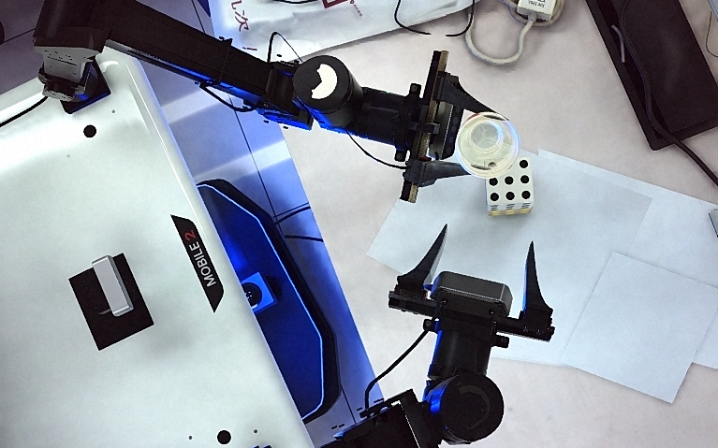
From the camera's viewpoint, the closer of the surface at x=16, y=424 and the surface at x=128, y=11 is the surface at x=128, y=11.
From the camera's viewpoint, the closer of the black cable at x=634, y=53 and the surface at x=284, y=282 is the black cable at x=634, y=53.
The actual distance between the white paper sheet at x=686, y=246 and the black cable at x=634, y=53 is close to 0.26 metres.
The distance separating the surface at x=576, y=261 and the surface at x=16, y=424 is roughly 0.79 metres.
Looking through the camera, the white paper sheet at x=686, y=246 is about 1.33 metres away.
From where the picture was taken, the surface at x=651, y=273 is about 1.33 metres away.
